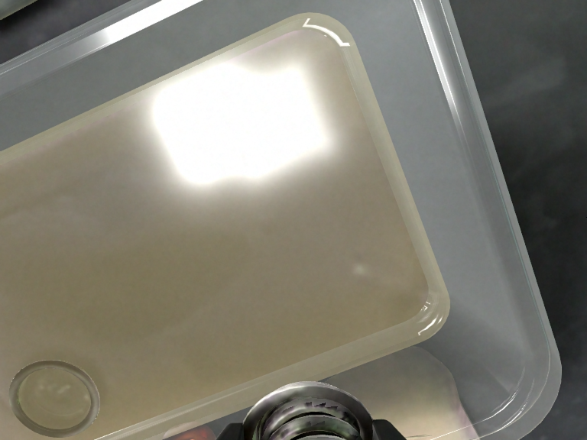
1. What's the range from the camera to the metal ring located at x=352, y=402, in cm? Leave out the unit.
10.3
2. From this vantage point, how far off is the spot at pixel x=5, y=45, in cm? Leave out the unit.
14.1
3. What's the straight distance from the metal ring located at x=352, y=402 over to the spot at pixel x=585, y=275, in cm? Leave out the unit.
9.5
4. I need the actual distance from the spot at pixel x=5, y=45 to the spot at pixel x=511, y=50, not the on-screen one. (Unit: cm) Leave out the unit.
12.4
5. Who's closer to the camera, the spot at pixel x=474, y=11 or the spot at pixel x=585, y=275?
spot at pixel x=474, y=11
